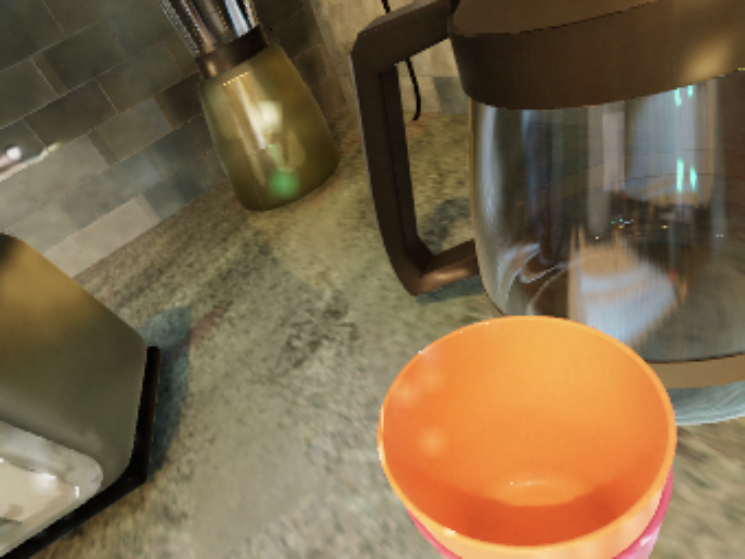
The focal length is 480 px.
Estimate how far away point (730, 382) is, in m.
0.18
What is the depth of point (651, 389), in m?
0.13
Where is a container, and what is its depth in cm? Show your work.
Position in the image: (272, 145)
Endpoints: (217, 154), (317, 104)
Size in the image = sqrt((317 - 217)**2 + (154 - 104)**2) = 112 px
Real size ~ 13.0 cm
Depth = focal length * real size / size in the image = 480 * 13.0 / 112 = 55.7 cm
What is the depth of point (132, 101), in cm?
63.2
